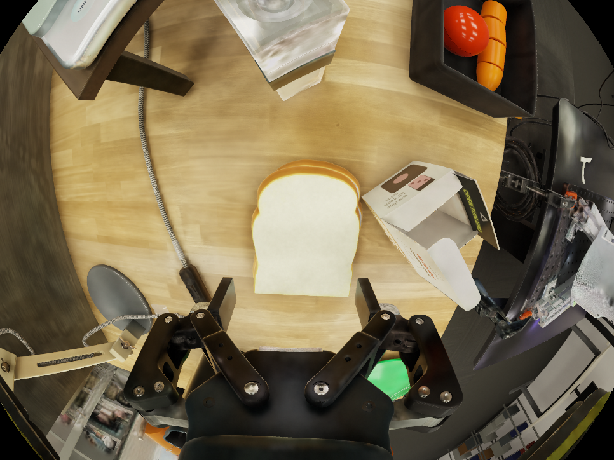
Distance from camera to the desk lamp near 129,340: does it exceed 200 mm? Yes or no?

yes

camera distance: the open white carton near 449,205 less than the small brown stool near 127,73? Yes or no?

no

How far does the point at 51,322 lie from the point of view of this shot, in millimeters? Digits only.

217

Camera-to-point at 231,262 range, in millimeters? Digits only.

283

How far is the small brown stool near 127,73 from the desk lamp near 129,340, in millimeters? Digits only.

370

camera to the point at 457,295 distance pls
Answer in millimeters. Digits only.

132

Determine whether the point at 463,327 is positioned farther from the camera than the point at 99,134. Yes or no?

yes

